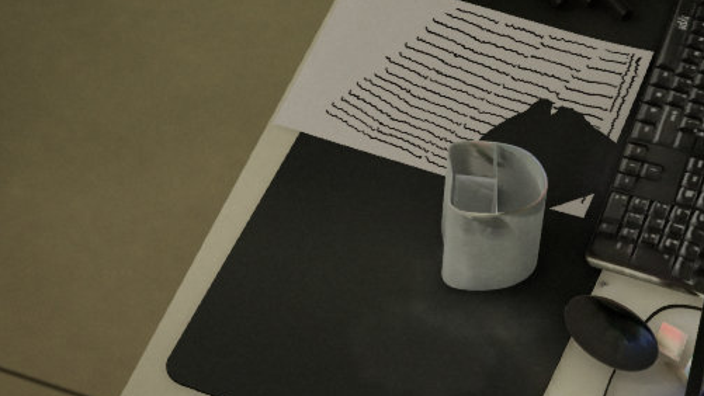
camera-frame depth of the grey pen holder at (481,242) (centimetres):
250
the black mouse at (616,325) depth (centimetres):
249
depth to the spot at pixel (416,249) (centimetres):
258
